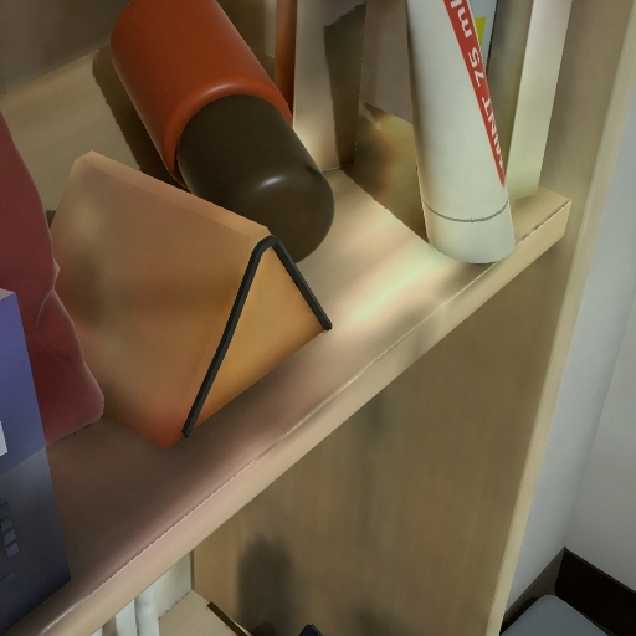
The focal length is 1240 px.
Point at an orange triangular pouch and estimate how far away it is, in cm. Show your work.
Position in the image: (196, 295)
Edge pixels: (72, 168), (240, 393)
Apparent span = √((240 − 72)² + (393 − 168)²) = 281 px
Physical span ≈ 9.2 cm
Distance from the camera = focal length × physical span ÷ apparent span = 1240 × 9.2 ÷ 281 = 40.6 cm
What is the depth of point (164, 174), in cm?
51.3
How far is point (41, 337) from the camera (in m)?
0.336
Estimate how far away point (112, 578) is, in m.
0.357
